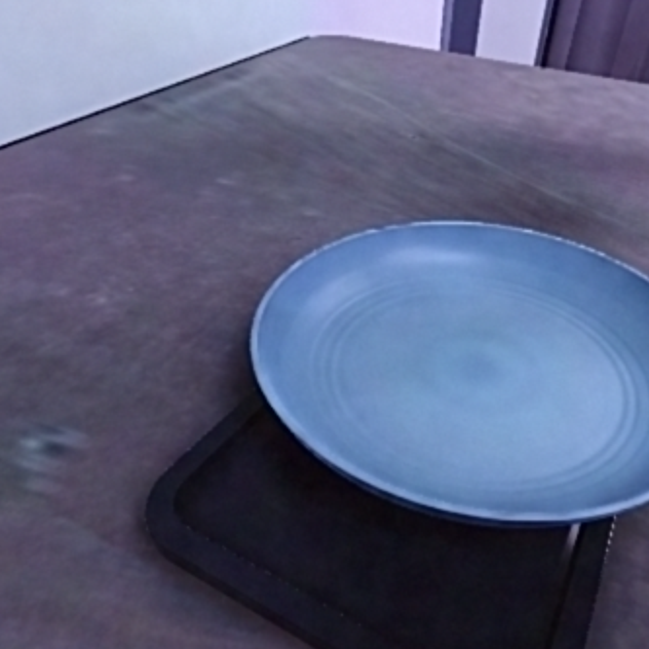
[INFO] the blue plate near column 499, row 384 distance to camera: 9.0 inches
[INFO] pixel column 634, row 180 camera range: 17.5 inches
[INFO] point-to-point distance the blue plate near column 499, row 384–pixel column 119, row 334: 7.6 inches
[INFO] sensor-to-pixel column 297, row 149 distance: 19.8 inches
[INFO] further back: pixel column 119, row 334 or pixel column 644, row 585: pixel column 119, row 334
